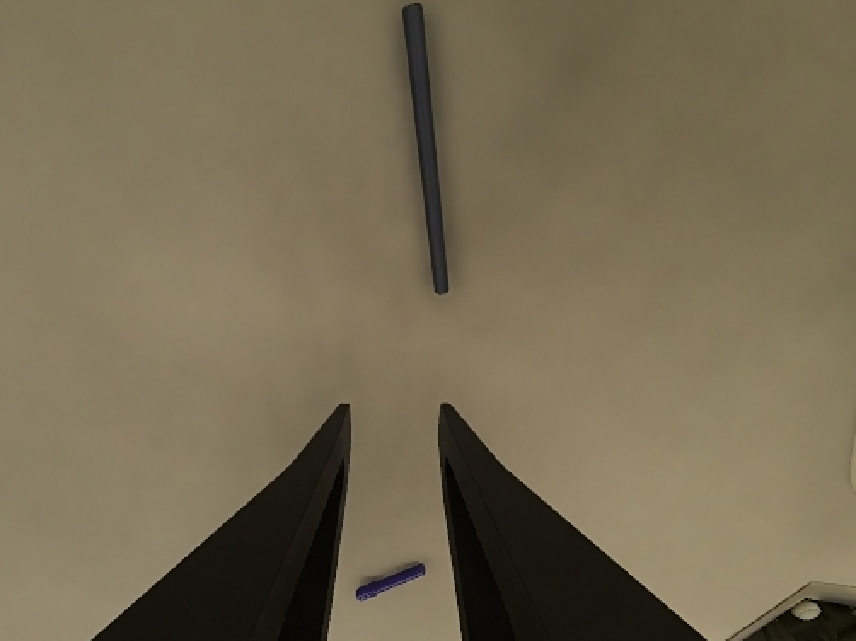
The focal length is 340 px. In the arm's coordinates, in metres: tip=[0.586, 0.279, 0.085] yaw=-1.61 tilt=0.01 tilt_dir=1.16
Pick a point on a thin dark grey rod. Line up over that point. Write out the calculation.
Thin dark grey rod: at (440, 271)
Where the gripper would land: (395, 349)
Offset right in the image ≈ 0.016 m
Offset up in the image ≈ 0.037 m
Image right, in the arm's axes = (cos(yaw), sin(yaw)) = (cos(-1.61), sin(-1.61)) = (-0.039, -0.999)
Image up, in the arm's axes = (-sin(yaw), cos(yaw)) = (0.999, -0.039)
Move = offset right * image right + offset up * image up = 0.016 * (-0.039, -0.999) + 0.037 * (0.999, -0.039) = (0.036, -0.017) m
New position = tip + move = (0.586, 0.279) + (0.036, -0.017) = (0.622, 0.262) m
Distance to move = sqrt(0.036^2 + (-0.017)^2) = 0.040 m
Lined up before moving (within 0.02 m)? 0.040 >= 0.02, so no
